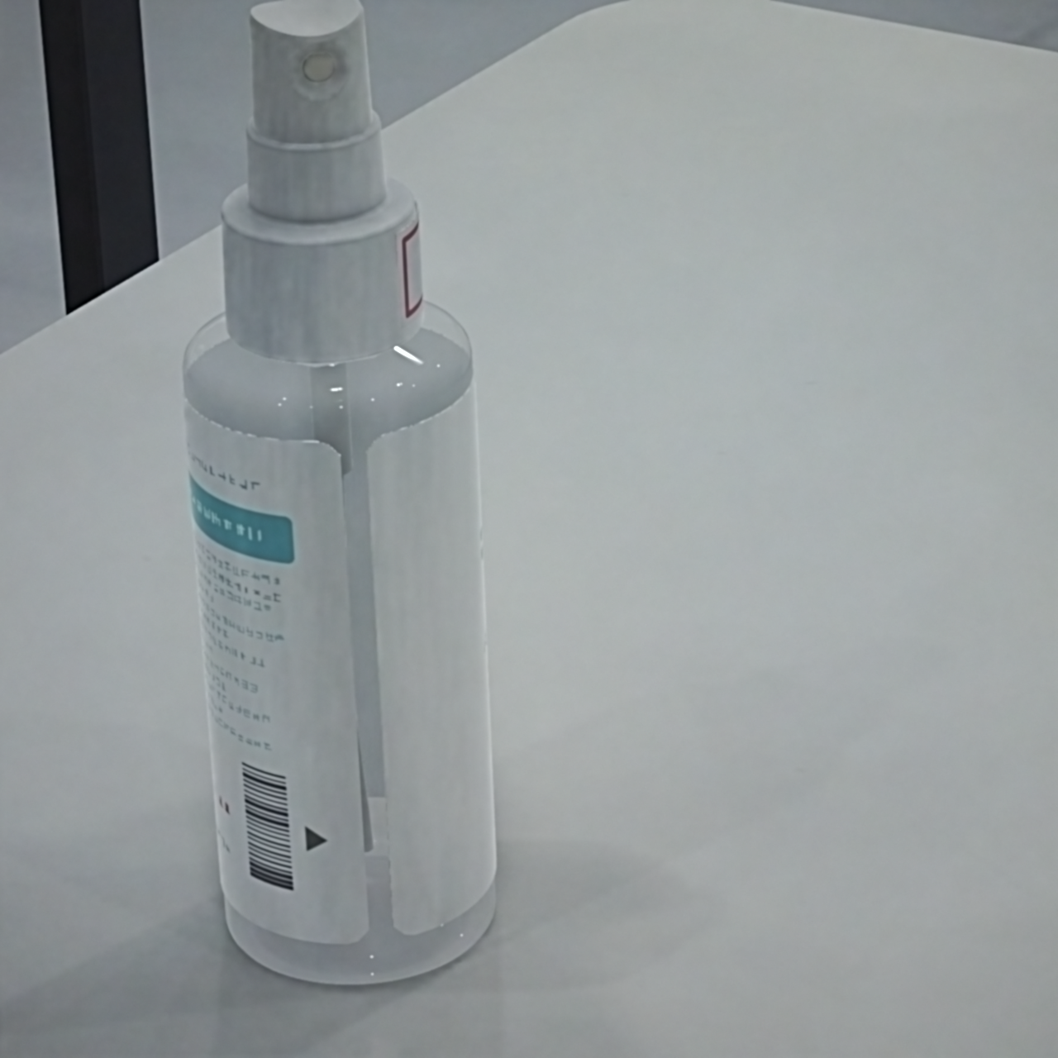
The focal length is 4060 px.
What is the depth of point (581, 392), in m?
0.741
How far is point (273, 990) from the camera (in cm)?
57.1
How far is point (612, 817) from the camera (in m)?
0.609
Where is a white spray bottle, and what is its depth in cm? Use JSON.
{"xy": [292, 450], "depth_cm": 53.1}
